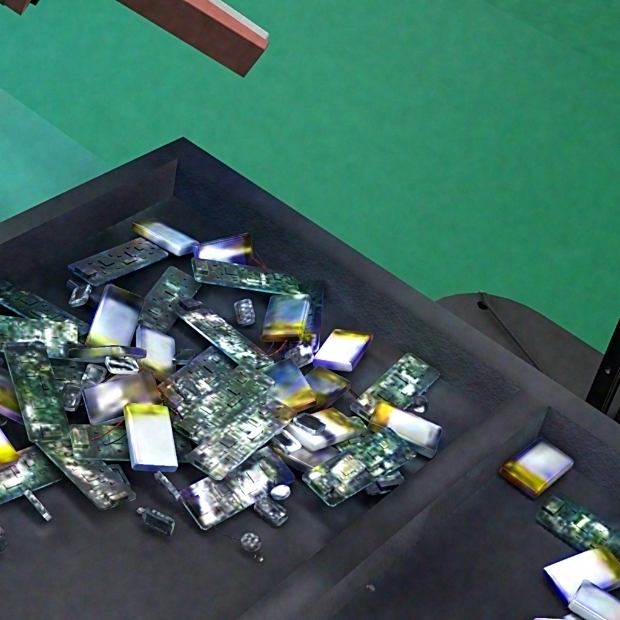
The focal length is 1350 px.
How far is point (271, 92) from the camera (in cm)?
215.5
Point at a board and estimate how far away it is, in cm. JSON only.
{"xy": [233, 451], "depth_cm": 54.4}
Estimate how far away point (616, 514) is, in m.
0.574
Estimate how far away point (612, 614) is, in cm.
51.2
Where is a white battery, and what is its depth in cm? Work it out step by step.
Location: (542, 462)
Endpoints: (522, 450), (551, 484)
Span in the image = sqrt((551 - 522)^2 + (484 - 450)^2) = 45 px
Physical span: about 2.0 cm
Depth = focal length * physical span / span in the image = 1350 * 2.0 / 45 = 60.0 cm
